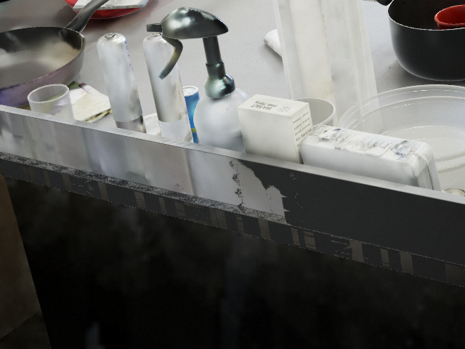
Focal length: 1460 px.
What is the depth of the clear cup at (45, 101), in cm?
246.8
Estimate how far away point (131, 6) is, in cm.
299.4
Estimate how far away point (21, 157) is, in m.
2.554
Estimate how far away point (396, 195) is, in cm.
201.0
